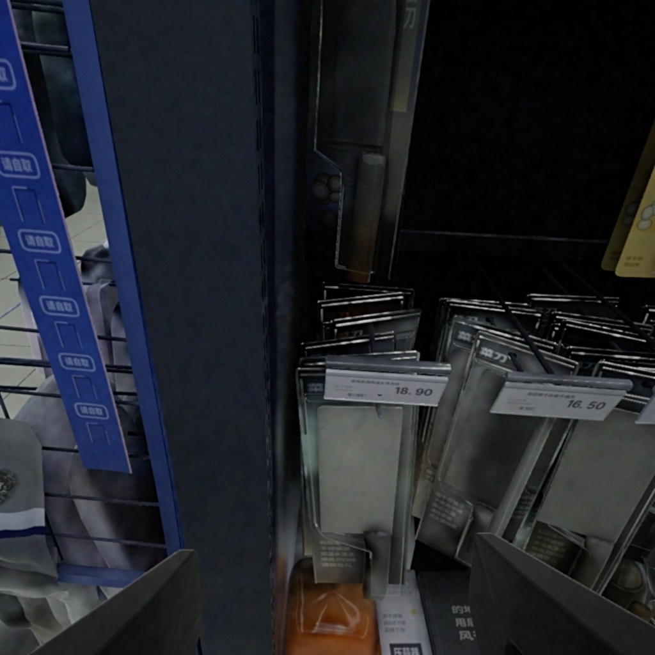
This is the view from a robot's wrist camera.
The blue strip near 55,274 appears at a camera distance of 0.302 m.
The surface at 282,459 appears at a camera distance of 0.478 m.
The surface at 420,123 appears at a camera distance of 0.694 m.
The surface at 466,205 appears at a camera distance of 0.751 m.
